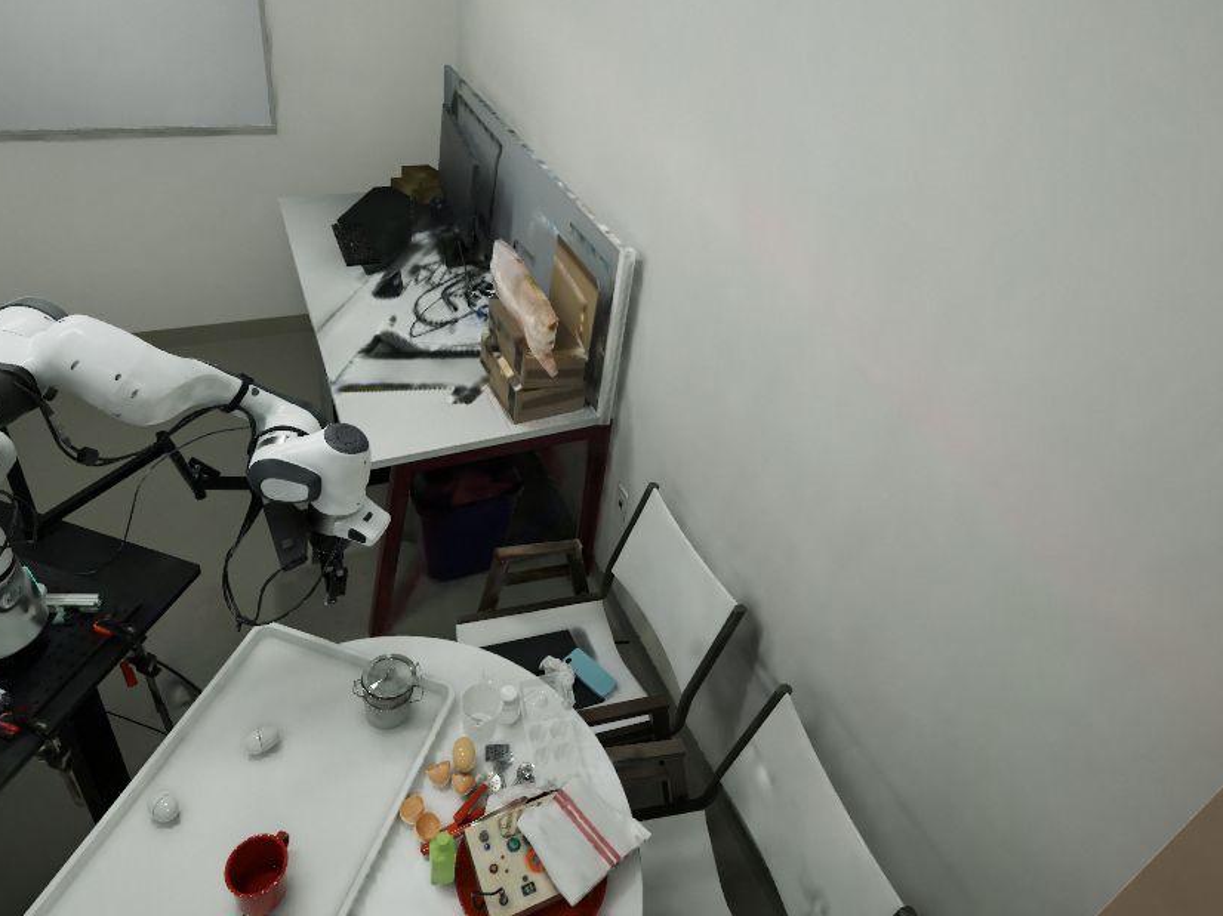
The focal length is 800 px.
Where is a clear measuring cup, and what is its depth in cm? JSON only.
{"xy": [486, 709], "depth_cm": 157.8}
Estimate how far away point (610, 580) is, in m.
2.296
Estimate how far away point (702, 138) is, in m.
1.849
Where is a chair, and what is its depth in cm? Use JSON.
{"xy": [683, 625], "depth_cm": 199.7}
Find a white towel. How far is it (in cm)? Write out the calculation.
Position in the image: (561, 827)
Endpoints: (542, 864), (609, 803)
Size in pixels = sqrt((609 - 542)**2 + (864 - 803)**2) = 91 px
True size ~ 16.1 cm
Depth = focal length * true size / size in pixels = 800 * 16.1 / 91 = 141.5 cm
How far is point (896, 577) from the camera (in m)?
1.461
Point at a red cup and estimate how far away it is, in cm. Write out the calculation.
Position in the image: (248, 869)
Endpoints: (223, 871), (287, 873)
Size in pixels = sqrt((287 - 223)**2 + (873 - 871)**2) = 64 px
True size ~ 9.5 cm
Depth = focal length * true size / size in pixels = 800 * 9.5 / 64 = 118.8 cm
